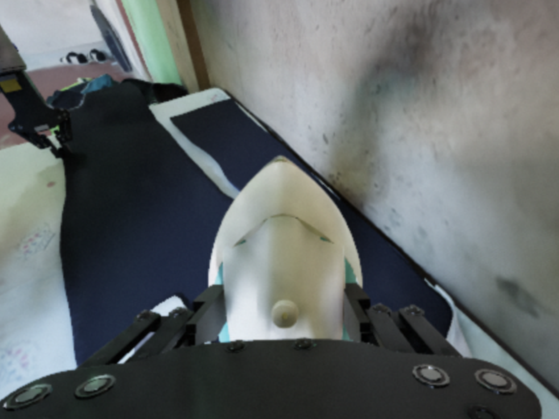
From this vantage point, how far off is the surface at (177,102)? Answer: around 27.7 inches
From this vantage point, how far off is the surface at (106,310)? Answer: around 14.0 inches
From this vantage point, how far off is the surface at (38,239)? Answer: around 17.6 inches
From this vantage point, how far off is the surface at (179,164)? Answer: around 21.2 inches
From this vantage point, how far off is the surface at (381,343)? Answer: around 2.8 inches
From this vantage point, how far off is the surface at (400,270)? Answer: around 14.2 inches
